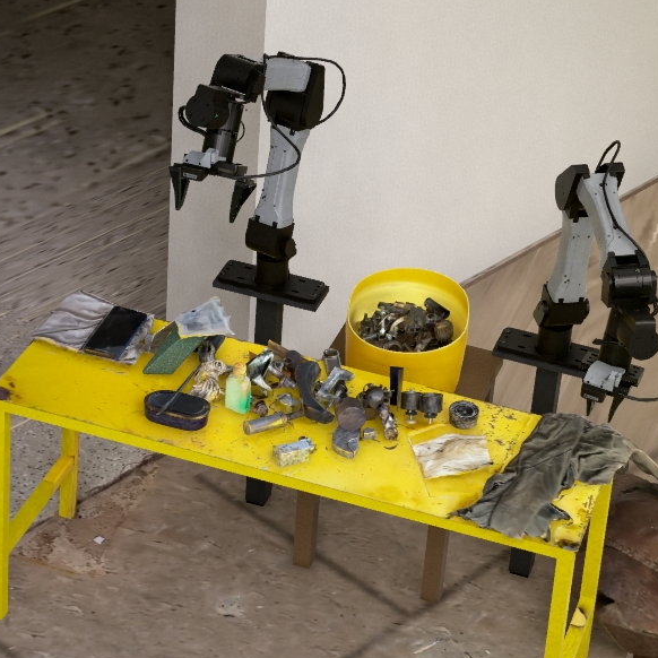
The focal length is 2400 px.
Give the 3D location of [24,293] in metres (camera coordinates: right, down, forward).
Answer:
(-0.689, -0.081, 5.434)

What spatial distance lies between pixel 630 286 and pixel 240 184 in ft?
2.303

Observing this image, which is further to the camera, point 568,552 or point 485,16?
point 485,16

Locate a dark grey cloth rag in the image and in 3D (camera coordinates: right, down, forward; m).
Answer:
(574, 450), at (0.433, 0.214, 4.229)

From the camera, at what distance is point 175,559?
473.2cm

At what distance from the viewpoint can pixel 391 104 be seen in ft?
16.721

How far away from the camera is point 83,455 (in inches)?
195.54

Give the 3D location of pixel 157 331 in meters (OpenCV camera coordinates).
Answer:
(-0.311, 0.005, 4.358)

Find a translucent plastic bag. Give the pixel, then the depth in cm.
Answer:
(188, 323), 433.2 cm

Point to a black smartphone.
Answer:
(110, 337)

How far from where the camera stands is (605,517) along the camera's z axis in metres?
4.359

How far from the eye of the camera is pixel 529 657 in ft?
14.955

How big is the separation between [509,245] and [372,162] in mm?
677

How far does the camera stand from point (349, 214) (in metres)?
5.158

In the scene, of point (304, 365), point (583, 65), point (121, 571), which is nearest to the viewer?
point (304, 365)

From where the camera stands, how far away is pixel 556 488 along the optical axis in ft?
13.570

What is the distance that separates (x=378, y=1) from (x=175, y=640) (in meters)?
1.366

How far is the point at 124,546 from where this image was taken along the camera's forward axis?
187.17 inches

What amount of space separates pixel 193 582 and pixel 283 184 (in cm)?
81.1

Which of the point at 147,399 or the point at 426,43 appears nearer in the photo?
the point at 147,399
